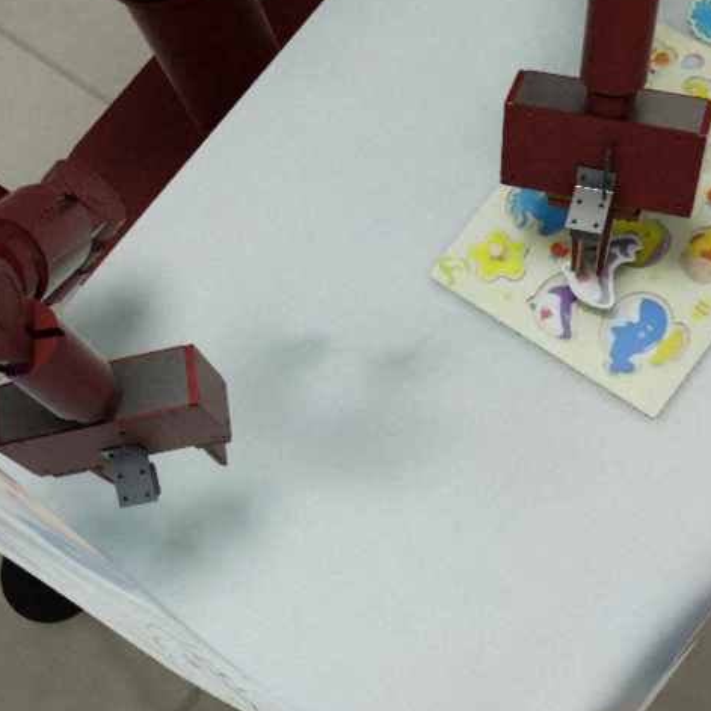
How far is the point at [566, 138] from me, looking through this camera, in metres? ~0.962 m.
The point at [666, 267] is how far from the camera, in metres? ~1.083 m.
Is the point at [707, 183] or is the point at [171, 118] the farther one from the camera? The point at [171, 118].
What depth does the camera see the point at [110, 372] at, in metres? ~0.834 m.
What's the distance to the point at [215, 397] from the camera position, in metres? ~0.883 m.
